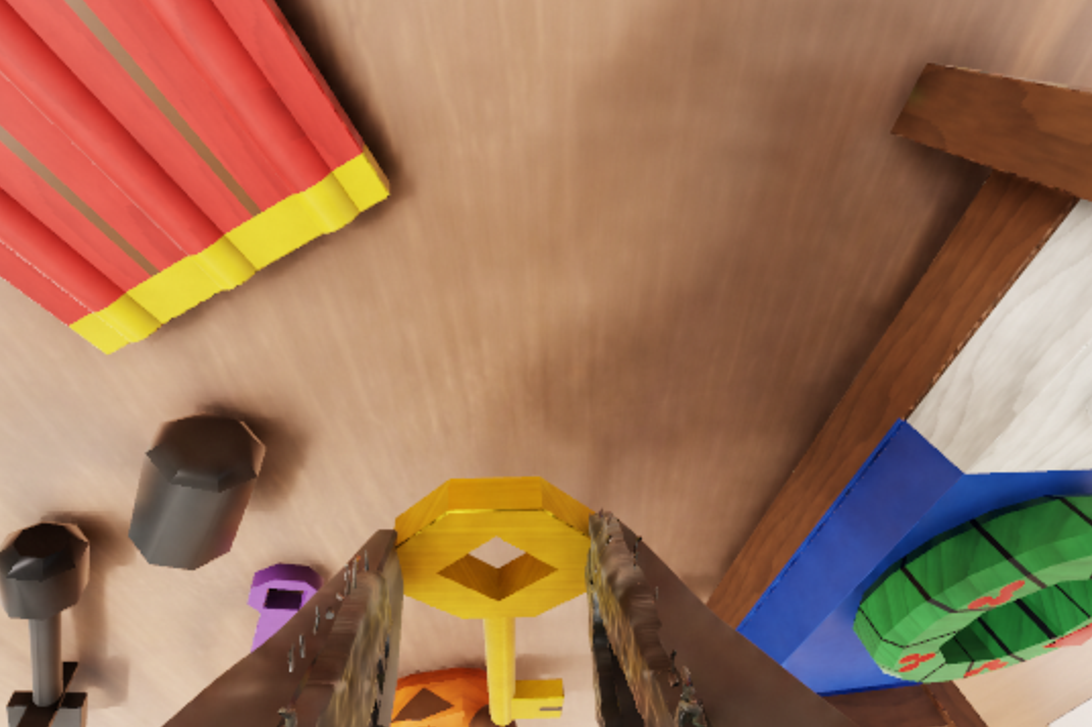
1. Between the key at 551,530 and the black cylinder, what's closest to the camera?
The key
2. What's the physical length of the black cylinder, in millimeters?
37 mm
